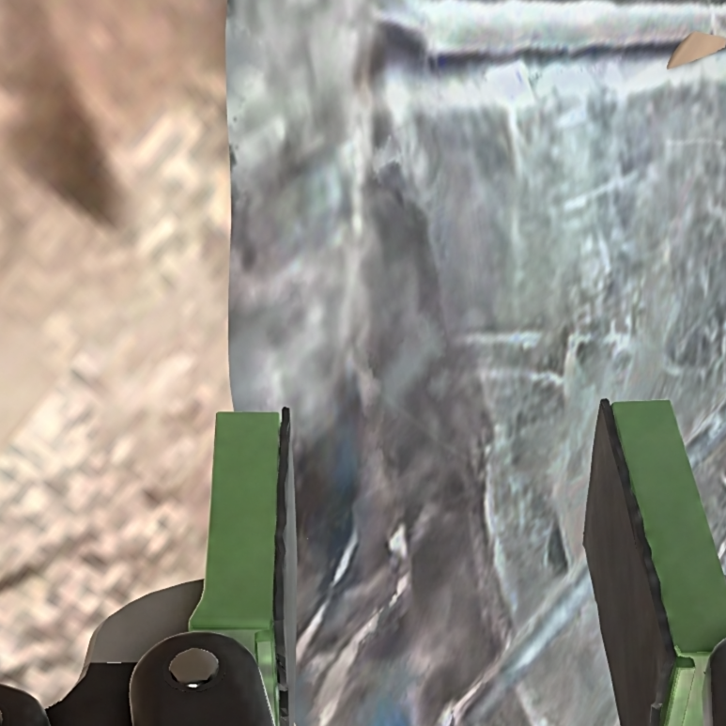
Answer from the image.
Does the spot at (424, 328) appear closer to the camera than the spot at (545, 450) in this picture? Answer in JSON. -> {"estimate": true}
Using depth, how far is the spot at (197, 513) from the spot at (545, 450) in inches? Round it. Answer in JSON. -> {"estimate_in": 3}
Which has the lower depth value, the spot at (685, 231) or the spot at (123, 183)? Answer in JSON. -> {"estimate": "spot at (123, 183)"}
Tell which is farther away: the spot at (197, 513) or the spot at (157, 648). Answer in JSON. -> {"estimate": "spot at (197, 513)"}
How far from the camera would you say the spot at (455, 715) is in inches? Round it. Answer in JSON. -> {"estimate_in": 10}
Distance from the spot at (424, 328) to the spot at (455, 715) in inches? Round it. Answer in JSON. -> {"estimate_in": 4}
